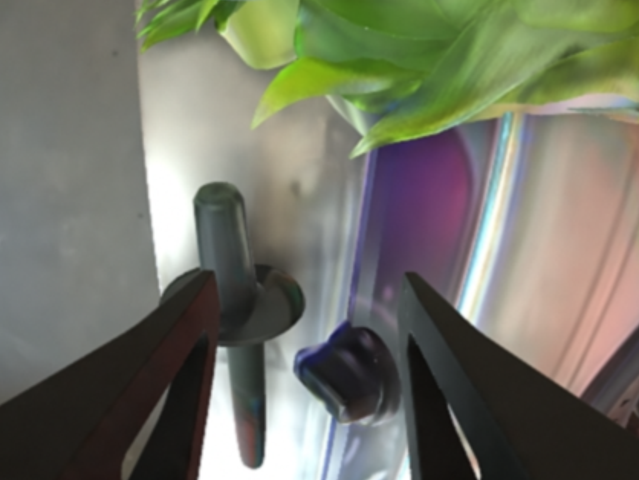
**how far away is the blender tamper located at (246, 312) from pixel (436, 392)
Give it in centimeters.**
Roughly 15.3 centimeters.

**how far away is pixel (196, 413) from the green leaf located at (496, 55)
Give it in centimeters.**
Roughly 11.0 centimeters.

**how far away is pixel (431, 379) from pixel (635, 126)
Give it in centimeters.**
Roughly 10.8 centimeters.

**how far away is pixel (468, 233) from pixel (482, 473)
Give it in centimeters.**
Roughly 11.0 centimeters.

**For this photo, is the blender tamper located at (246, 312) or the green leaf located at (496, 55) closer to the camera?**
The green leaf.

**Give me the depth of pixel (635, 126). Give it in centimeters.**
Roughly 13.0 centimeters.

